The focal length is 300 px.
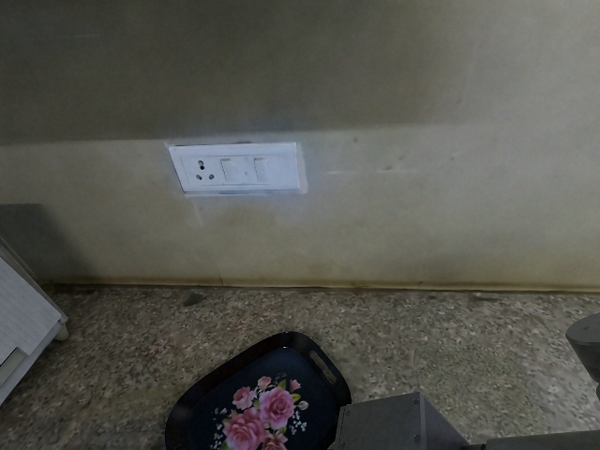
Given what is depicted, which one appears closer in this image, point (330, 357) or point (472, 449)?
point (472, 449)

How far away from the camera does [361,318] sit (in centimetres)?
62.9

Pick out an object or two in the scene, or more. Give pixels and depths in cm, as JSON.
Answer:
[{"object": "wall socket", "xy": [216, 172], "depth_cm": 52.2}]

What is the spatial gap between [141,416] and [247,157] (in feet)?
1.557

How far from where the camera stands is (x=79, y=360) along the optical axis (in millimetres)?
603

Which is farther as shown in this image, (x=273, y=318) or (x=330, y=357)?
(x=273, y=318)

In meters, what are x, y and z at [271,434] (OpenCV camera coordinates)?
(-0.045, 0.328, 0.473)

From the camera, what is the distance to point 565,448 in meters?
0.203

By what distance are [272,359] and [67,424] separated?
35.6cm

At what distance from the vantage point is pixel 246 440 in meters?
0.470

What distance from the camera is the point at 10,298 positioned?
0.512 m

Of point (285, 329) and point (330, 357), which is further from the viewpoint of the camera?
point (285, 329)

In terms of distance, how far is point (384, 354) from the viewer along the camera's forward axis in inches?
22.17

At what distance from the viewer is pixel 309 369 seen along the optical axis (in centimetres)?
54.8

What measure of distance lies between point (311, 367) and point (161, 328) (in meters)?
0.335

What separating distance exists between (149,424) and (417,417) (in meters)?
0.473

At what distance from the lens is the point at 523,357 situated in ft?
1.768

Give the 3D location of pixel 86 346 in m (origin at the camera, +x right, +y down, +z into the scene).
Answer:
(-0.443, 0.252, 0.627)
